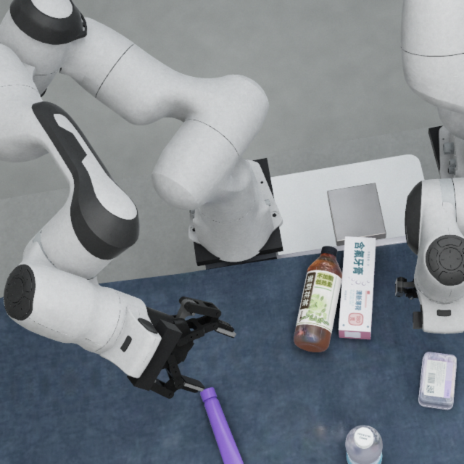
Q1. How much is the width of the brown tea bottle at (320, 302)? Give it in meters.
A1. 0.06

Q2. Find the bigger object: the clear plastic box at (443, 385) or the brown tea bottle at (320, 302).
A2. brown tea bottle

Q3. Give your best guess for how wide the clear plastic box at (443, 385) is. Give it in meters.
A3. 0.06

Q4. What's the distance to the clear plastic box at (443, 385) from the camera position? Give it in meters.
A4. 1.69

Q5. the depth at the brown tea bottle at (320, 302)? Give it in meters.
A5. 1.74

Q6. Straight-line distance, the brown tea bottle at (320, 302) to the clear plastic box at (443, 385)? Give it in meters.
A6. 0.26

